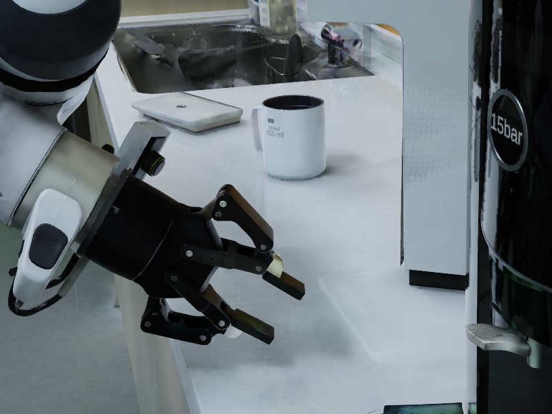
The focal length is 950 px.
Say the depth of the white mug at (304, 145). (in meters)
Answer:
1.231 m
Pixel (174, 163) — depth (meters)?
Answer:
1.337 m
Which object lies further away from the lens, pixel (231, 169) or pixel (50, 154)?
Answer:
Pixel (231, 169)
how far apart the white mug at (304, 145) and pixel (231, 169)
(in meters)
Answer:
0.125 m
Roughly how far is pixel (174, 163) from pixel (298, 369) in the actual scene (meters)?
Answer:
0.603 m
Which is farther from the spot the photo was taken from, pixel (546, 304) or pixel (223, 398)?
Answer:
Pixel (223, 398)
Work out how far pixel (223, 398) is from pixel (50, 154). (in meters)
Answer:
0.232 m
